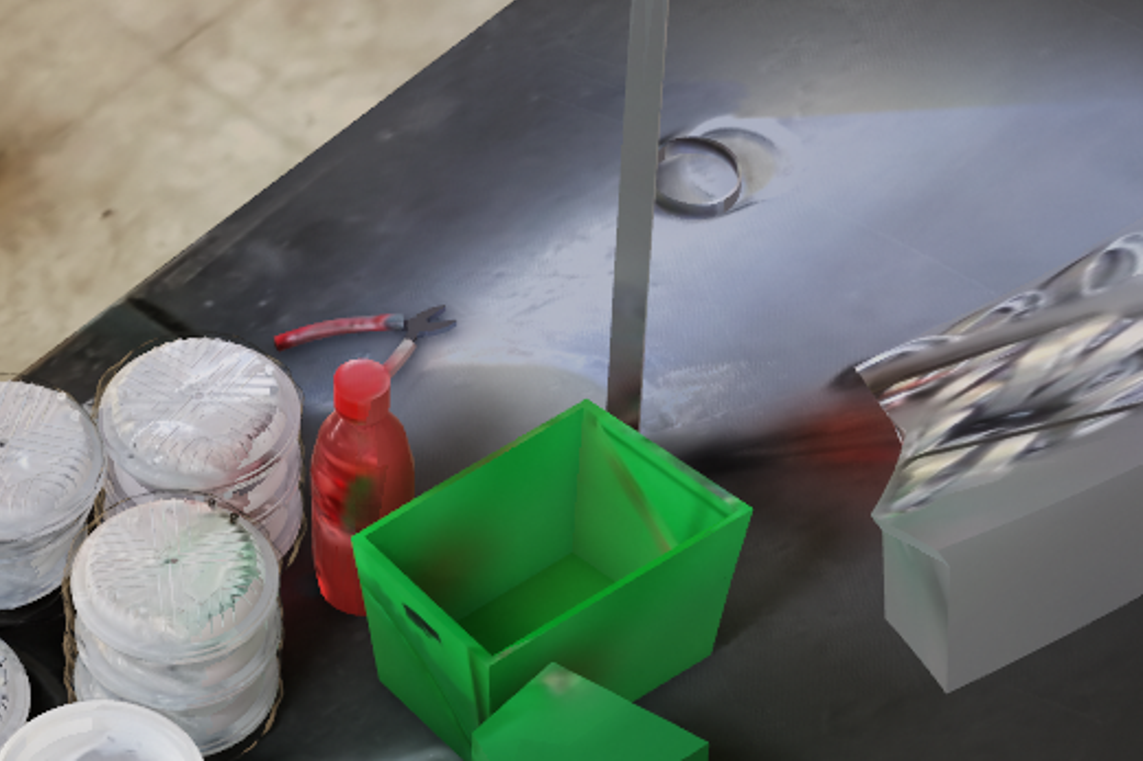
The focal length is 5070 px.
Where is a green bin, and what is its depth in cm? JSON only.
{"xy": [654, 549], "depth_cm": 422.4}
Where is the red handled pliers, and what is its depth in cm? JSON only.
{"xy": [398, 360], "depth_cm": 446.7}
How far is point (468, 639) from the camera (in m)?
4.03
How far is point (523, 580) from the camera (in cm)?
428.1
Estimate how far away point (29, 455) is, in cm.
417.5
